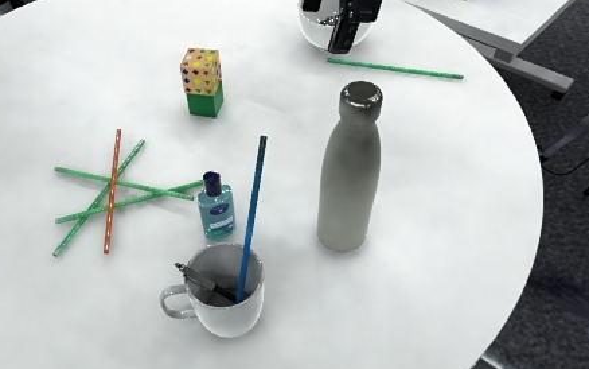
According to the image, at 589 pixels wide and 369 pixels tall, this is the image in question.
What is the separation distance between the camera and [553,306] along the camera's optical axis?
149.3cm

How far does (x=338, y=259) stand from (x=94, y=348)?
0.344 m

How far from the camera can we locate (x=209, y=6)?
1162 millimetres

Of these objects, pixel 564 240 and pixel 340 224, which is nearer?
pixel 340 224

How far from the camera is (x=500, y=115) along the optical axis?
91.3cm

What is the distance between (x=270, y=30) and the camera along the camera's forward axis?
1.094 m

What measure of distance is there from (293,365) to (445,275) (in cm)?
24.2

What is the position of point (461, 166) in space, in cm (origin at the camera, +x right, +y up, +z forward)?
(25.8, 2.5, 83.0)

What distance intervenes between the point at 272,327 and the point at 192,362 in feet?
0.357

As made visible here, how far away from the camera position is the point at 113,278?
676mm

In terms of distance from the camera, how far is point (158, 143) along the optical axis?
33.91 inches

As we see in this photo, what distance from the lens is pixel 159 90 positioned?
3.144 feet

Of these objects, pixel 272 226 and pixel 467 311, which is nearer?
pixel 467 311

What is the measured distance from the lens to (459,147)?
0.859 metres

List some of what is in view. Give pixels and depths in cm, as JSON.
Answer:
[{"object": "small teal bottle", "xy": [221, 208], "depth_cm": 67.7}, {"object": "grey bottle", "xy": [358, 158], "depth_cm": 57.9}, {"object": "blue straw", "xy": [264, 146], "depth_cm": 56.9}]

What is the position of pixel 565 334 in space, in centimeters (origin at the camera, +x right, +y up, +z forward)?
(73.5, -41.4, 143.4)

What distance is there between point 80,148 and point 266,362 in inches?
19.84

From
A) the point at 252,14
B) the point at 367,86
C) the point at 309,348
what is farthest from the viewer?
the point at 252,14
